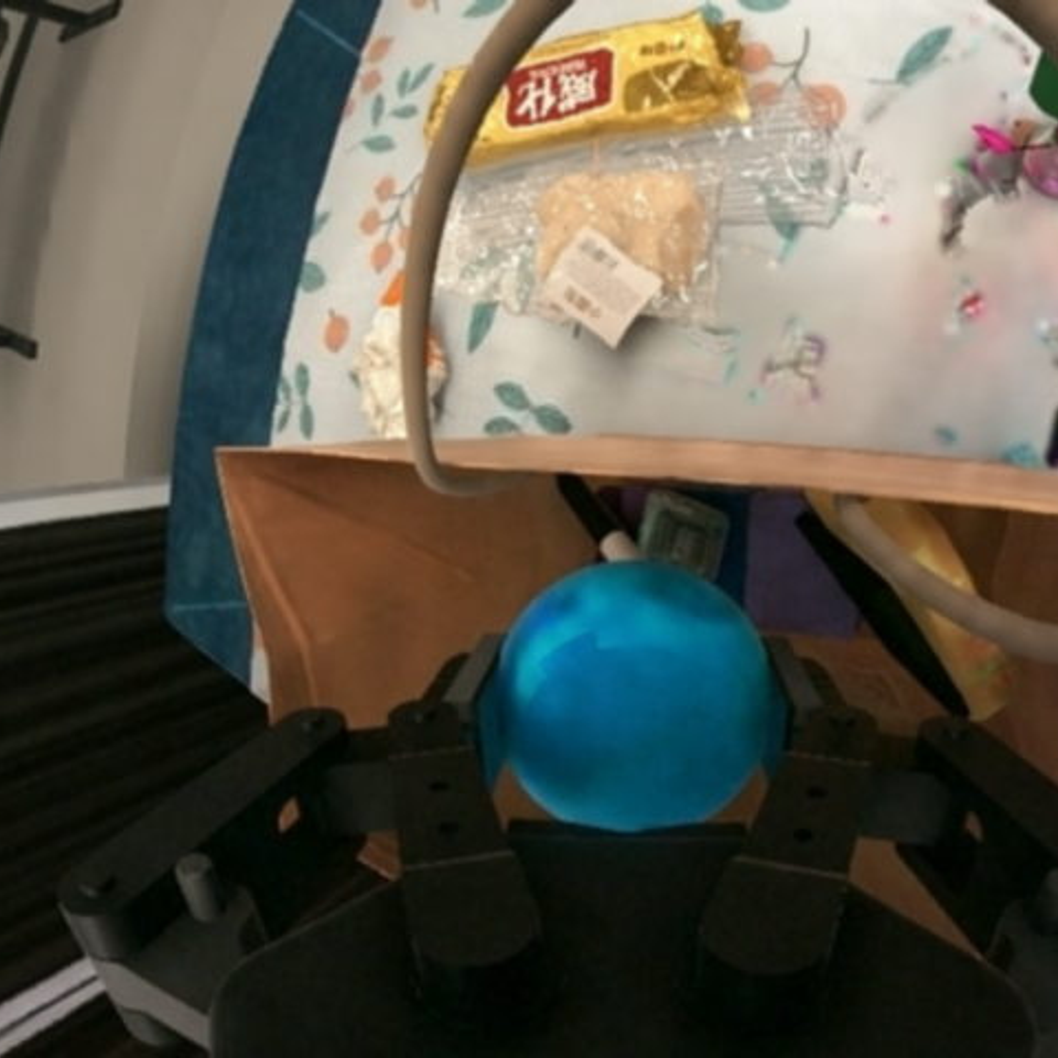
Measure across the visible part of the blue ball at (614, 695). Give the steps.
True size ≈ 5.1 cm
Edge pixels: (498, 695), (769, 695)
Size in the image = 769 - 498 = 271 px
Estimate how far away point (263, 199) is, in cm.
46.4
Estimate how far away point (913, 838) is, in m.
0.101
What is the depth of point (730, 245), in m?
0.343
